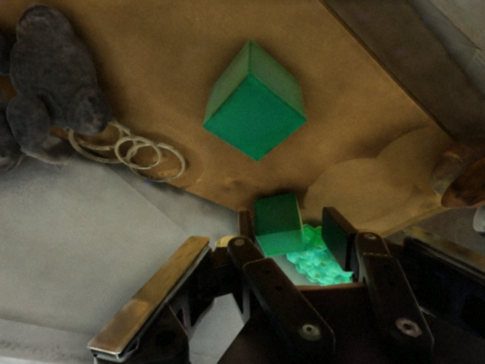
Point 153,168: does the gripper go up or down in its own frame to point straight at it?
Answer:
up
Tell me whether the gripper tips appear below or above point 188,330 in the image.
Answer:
above
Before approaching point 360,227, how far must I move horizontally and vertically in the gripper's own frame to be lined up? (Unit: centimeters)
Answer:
6.7 cm right, 2.4 cm down
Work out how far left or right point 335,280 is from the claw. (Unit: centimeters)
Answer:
4.0 cm right
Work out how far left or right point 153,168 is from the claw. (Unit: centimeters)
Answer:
8.3 cm left
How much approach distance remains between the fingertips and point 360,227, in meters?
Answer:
0.035 m
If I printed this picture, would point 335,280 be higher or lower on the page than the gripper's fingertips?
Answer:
lower
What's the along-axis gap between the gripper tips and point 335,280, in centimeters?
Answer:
0.8 cm
